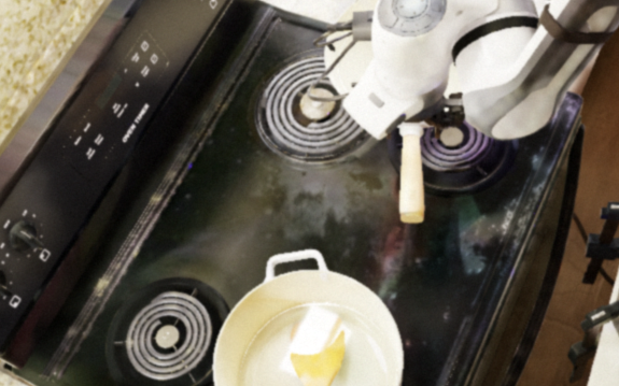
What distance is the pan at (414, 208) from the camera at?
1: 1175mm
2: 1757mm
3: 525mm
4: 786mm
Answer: 1: 1175mm
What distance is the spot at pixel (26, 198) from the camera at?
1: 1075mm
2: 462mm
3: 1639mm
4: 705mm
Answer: 1: 1075mm
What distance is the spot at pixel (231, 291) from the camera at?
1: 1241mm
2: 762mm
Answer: 1: 1241mm
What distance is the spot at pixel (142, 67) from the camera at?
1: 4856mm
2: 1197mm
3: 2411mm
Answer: 2: 1197mm
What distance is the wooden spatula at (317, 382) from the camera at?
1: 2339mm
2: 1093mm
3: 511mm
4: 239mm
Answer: 2: 1093mm
